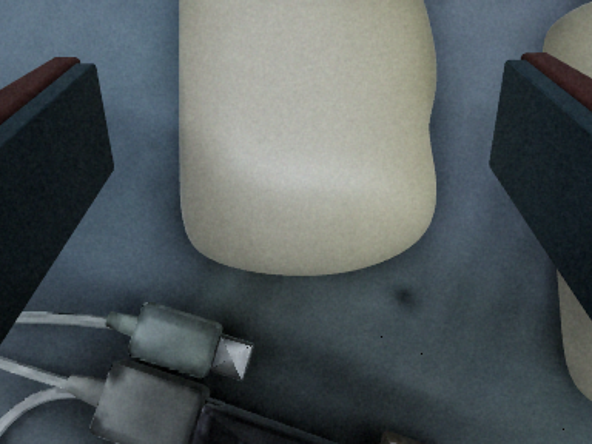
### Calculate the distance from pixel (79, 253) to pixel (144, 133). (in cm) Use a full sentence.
Taking depth into account, pixel (79, 253) and pixel (144, 133) are 3.2 cm apart.

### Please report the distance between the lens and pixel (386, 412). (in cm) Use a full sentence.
The distance from the camera to pixel (386, 412) is 13.1 cm.

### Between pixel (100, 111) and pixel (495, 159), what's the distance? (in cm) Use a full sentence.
The distance separating pixel (100, 111) and pixel (495, 159) is roughly 6.8 cm.

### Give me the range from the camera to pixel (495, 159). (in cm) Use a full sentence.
Measured from the camera, pixel (495, 159) is 10.4 cm away.

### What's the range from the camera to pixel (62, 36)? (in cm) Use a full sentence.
The picture puts pixel (62, 36) at a depth of 14.8 cm.

